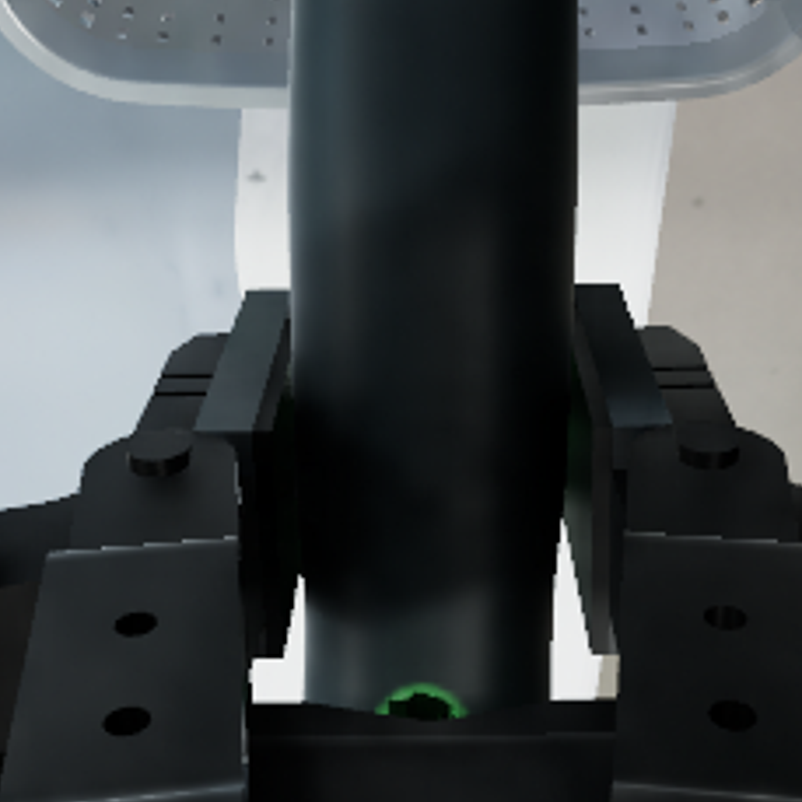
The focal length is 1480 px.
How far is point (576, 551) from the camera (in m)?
0.14
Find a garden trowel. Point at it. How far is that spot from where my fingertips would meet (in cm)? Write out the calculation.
Where the fingertips would meet: at (434, 395), depth ~ 15.5 cm
Garden trowel: at (404, 520), depth ~ 12.9 cm
Ahead = object depth - fingertip depth = 12.9 - 15.5 = -2.6 cm
Right of the fingertips ~ -0.3 cm
Down from the fingertips ~ 0.8 cm
Straight-line distance = sqrt(ahead**2 + right**2 + down**2) = sqrt((-2.6)**2 + (-0.3)**2 + 0.8**2) = 2.7 cm
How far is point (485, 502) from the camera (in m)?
0.13
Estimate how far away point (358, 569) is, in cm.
13.1
